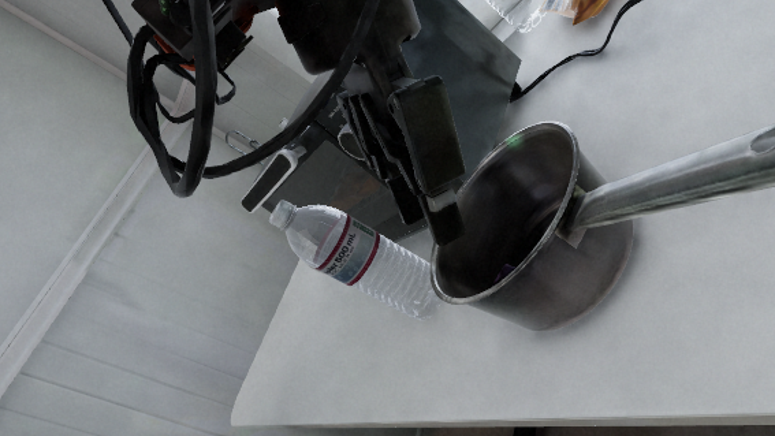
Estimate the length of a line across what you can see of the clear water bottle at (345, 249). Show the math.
True span ~ 17.7 cm
Endpoints: (289, 217), (441, 304)
Apparent span = sqrt((441 - 289)**2 + (304 - 217)**2) = 175 px
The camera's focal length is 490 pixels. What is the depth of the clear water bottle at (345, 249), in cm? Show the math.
Distance = focal length * true span / apparent span = 490 * 17.7 / 175 = 49.6 cm
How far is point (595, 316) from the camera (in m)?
0.34
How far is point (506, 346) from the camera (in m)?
0.41
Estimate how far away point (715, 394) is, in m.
0.25
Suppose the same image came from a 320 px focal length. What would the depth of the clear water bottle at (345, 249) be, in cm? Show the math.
Distance = focal length * true span / apparent span = 320 * 17.7 / 175 = 32.4 cm
